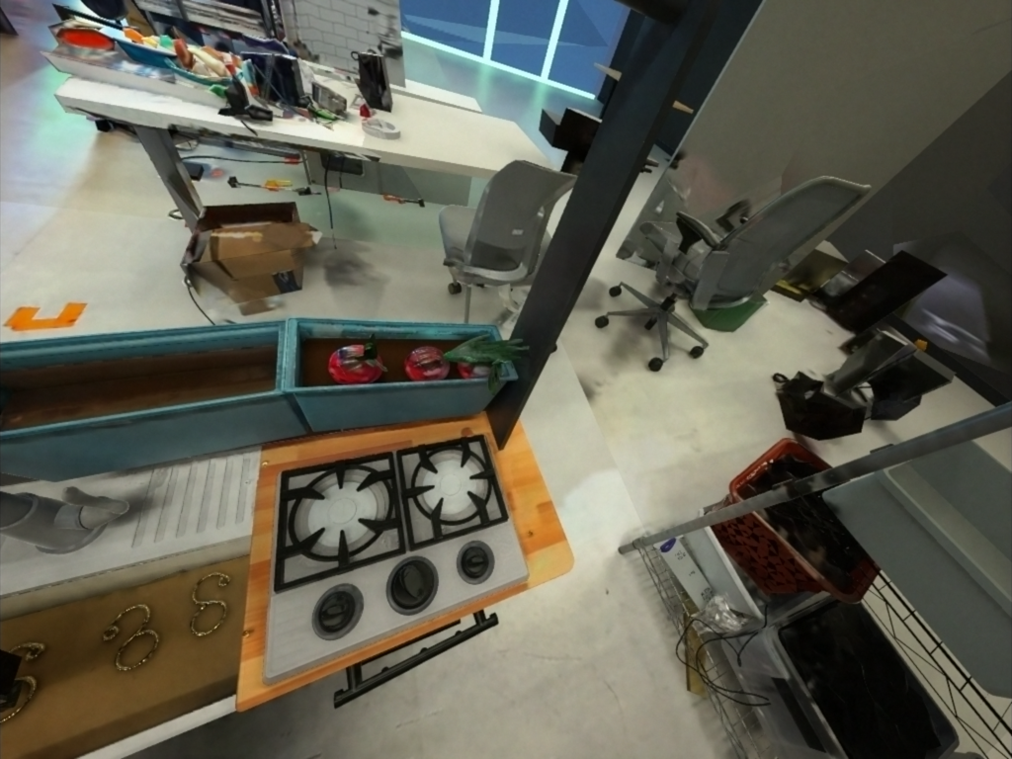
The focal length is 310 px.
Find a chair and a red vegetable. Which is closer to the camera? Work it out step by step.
Chair: at (507, 207), depth ≈ 85.7 cm
Red vegetable: at (428, 357), depth ≈ 36.9 cm
Depths: 36.9 < 85.7
Closer to the camera: red vegetable
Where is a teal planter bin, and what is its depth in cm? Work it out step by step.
Pixel: (150, 399)
Edge pixels: (143, 330), (155, 463)
Apparent span = √((155 − 143)² + (463 − 330)²) = 134 px
Real span ≈ 14.7 cm
Depth = focal length × real span / apparent span = 310 × 14.7 / 134 = 34.0 cm
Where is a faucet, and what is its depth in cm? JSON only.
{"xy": [95, 515], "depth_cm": 31.3}
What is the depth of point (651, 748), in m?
0.78
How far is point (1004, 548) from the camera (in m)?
0.61
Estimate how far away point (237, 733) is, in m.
0.64
